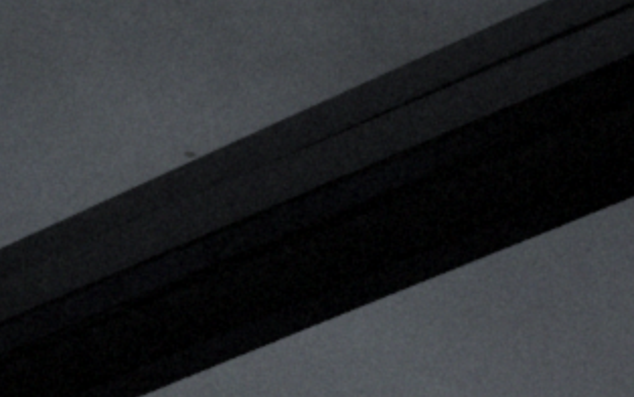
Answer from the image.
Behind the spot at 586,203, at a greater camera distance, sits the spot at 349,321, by 0.239 meters.
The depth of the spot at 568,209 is 0.153 meters.
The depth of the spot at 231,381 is 0.397 meters.
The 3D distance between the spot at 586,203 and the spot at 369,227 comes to 0.032 meters.
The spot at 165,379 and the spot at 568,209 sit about 0.057 meters from each other.
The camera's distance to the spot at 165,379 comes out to 0.157 meters.
